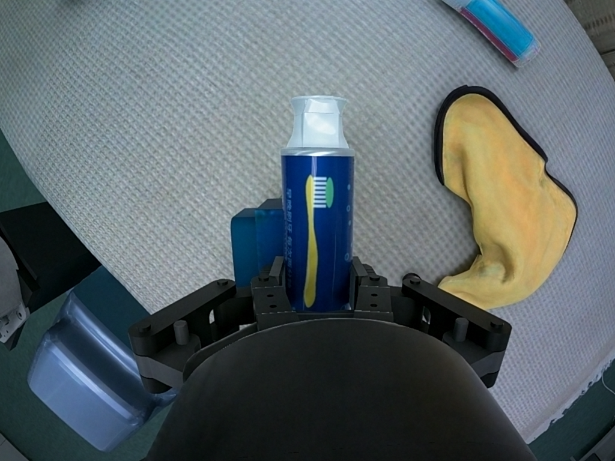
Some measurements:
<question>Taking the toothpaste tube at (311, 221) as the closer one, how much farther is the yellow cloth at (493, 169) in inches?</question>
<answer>Approx. 5.6 in.</answer>
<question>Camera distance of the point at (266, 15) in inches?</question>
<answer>Approx. 11.2 in.</answer>
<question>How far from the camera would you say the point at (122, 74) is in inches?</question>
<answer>Approx. 11.6 in.</answer>
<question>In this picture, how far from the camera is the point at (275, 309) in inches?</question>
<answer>Approx. 4.0 in.</answer>
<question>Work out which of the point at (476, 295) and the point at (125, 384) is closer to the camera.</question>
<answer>The point at (476, 295).</answer>
